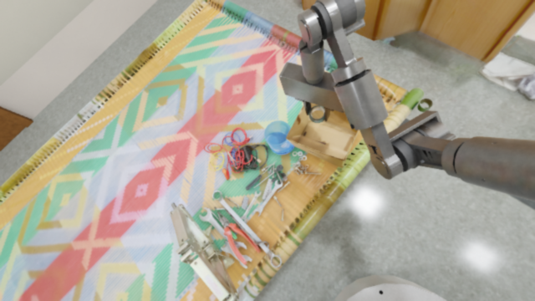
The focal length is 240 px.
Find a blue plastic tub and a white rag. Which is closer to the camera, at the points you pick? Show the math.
Blue plastic tub: pixel (274, 133), depth ≈ 80.8 cm
White rag: pixel (511, 72), depth ≈ 115.5 cm
Compare the depths: 80.8 < 115.5
Closer: blue plastic tub
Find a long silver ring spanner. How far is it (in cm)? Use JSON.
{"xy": [241, 221], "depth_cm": 78.4}
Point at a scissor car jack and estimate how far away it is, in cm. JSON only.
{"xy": [211, 257], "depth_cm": 78.9}
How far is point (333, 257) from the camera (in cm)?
109.8
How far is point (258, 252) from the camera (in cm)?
75.2
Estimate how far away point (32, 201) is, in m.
1.077
